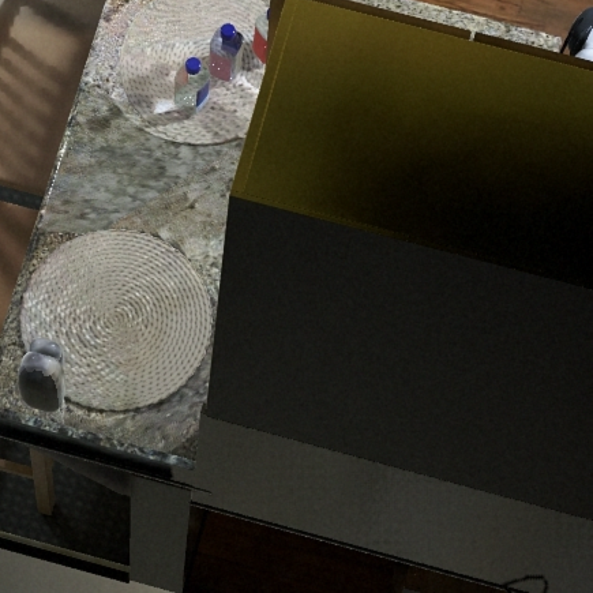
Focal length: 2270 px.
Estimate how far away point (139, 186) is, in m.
4.605
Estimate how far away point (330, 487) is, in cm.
414.0
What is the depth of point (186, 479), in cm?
436.2
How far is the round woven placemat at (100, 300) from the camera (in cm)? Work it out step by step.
Real size ≈ 37.9 cm
Opposite edges: (55, 249), (179, 387)
Apparent size = √((179 - 55)² + (387 - 249)²) = 186 px
Depth = focal length × real size / apparent size = 2270 × 37.9 / 186 = 462.5 cm
